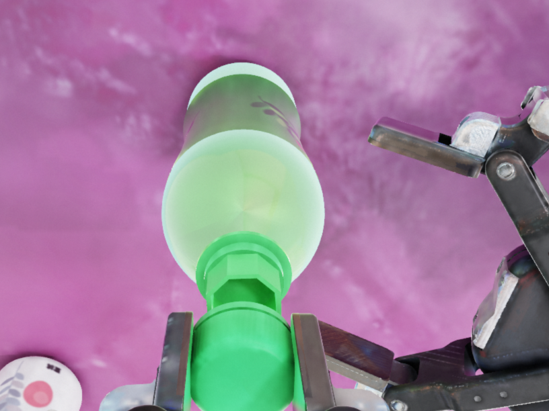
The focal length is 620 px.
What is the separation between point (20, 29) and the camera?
1.127ft

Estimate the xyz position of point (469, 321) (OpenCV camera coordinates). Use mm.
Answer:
(137, 82, 447)

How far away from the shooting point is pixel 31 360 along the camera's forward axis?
1.413 feet

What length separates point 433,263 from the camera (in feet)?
1.395

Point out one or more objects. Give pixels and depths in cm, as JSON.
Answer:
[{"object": "green drink bottle", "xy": [226, 230], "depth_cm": 20.6}]

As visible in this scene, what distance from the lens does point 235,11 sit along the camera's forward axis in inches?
13.65

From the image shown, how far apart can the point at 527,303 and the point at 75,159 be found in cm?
27.3

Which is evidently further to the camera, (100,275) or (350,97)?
(100,275)

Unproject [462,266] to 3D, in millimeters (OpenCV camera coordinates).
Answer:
(126, 41, 427)

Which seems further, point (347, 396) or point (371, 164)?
point (371, 164)

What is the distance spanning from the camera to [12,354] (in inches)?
17.34

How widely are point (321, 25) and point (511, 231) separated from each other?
0.612 feet

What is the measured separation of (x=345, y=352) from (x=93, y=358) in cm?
25.9

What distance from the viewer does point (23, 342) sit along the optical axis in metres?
0.437

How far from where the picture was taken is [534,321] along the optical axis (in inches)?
8.58

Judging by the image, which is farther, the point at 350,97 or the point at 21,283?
the point at 21,283

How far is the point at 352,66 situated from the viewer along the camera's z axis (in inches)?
14.34
